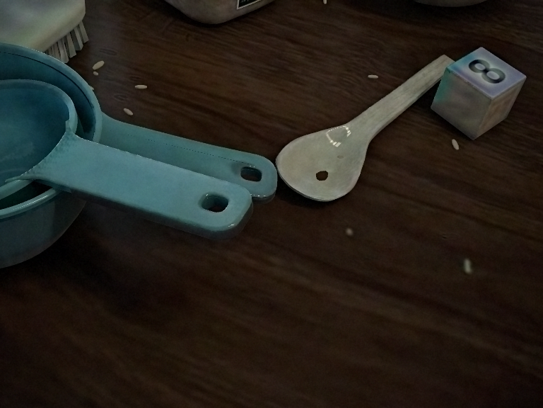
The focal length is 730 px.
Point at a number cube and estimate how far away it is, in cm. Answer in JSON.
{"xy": [473, 93], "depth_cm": 35.6}
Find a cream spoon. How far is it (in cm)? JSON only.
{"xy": [292, 160], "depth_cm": 34.0}
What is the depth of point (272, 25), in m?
0.415
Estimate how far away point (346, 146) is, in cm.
35.4
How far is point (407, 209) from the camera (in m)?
0.337
